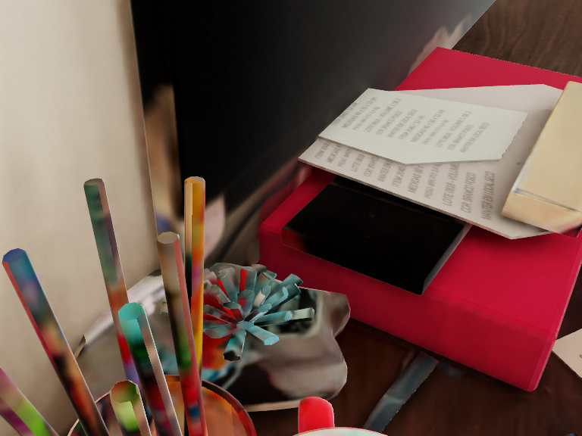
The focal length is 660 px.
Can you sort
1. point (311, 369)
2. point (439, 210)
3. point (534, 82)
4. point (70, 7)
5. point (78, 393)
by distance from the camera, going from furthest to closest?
point (534, 82)
point (439, 210)
point (311, 369)
point (70, 7)
point (78, 393)

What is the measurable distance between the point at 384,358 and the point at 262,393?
0.302 ft

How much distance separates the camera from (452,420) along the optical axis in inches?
13.86

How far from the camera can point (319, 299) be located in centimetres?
35.3

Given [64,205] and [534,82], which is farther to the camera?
[534,82]

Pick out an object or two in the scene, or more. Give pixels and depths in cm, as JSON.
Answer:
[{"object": "pen", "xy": [169, 269], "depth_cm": 21.7}, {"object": "thin blue-grey strip", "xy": [393, 403], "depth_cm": 35.2}]

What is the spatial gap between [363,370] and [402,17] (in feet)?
0.94

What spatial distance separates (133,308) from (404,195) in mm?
244

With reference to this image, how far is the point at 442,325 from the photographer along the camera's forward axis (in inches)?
14.62

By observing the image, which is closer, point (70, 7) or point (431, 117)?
point (70, 7)

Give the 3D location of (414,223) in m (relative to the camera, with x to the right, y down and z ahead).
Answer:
(0.073, 0.003, 0.390)

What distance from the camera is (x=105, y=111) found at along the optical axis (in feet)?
0.98

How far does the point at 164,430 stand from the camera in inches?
8.73

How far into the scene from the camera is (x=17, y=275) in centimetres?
20.6

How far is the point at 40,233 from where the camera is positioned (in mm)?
285

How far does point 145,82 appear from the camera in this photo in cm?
29.6

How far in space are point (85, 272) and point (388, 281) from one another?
16.1 centimetres

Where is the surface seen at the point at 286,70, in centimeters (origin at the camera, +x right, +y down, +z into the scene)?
(-0.2, -8.5, 37.6)
